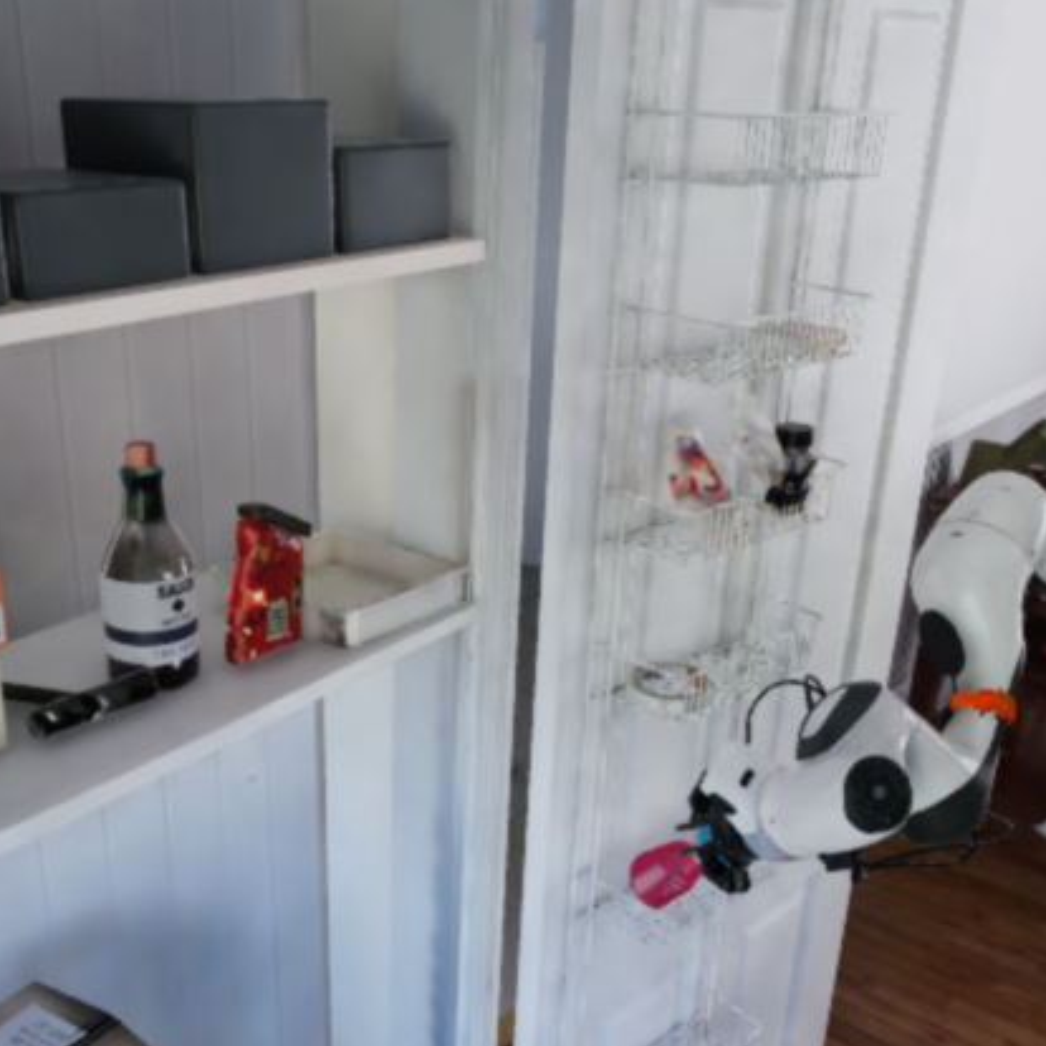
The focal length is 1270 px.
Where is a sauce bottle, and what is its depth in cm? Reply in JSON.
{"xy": [168, 625], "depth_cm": 115.3}
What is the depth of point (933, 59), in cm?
156.2
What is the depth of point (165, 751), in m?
1.075
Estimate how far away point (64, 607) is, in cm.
132.0
